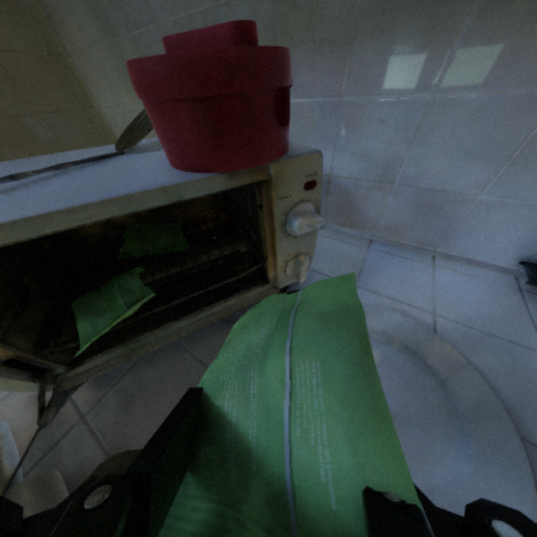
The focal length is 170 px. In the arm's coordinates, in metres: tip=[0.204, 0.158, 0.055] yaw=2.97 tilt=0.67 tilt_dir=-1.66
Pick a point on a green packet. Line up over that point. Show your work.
Green packet: at (116, 297)
Where the gripper would land: (267, 415)
Offset right in the picture: about -0.168 m
Offset up in the picture: about 0.100 m
Picture right, in the arm's axes = (cos(yaw), sin(yaw)) = (cos(2.97), sin(2.97)) = (-0.985, 0.171)
Picture up, in the arm's axes = (-sin(yaw), cos(yaw)) = (-0.171, -0.985)
Move = offset right * picture right + offset up * picture up = -0.168 * (-0.985, 0.171) + 0.100 * (-0.171, -0.985) = (0.148, -0.127) m
New position = tip + move = (0.204, 0.158) + (0.148, -0.127) = (0.352, 0.031) m
Length of the move = sqrt(0.148^2 + (-0.127)^2) = 0.195 m
Lined up to begin with (within 0.02 m)? 0.195 >= 0.02, so no
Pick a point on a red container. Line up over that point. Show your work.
Red container: at (218, 123)
Where the gripper would land: (267, 415)
Offset right in the picture: about -0.021 m
Offset up in the picture: about 0.139 m
Picture right, in the arm's axes = (cos(yaw), sin(yaw)) = (cos(2.97), sin(2.97)) = (-0.985, 0.171)
Picture up, in the arm's axes = (-sin(yaw), cos(yaw)) = (-0.171, -0.985)
Move = offset right * picture right + offset up * picture up = -0.021 * (-0.985, 0.171) + 0.139 * (-0.171, -0.985) = (-0.003, -0.141) m
New position = tip + move = (0.204, 0.158) + (-0.003, -0.141) = (0.201, 0.017) m
Length of the move = sqrt((-0.003)^2 + (-0.141)^2) = 0.141 m
Lined up to begin with (within 0.02 m)? 0.141 >= 0.02, so no
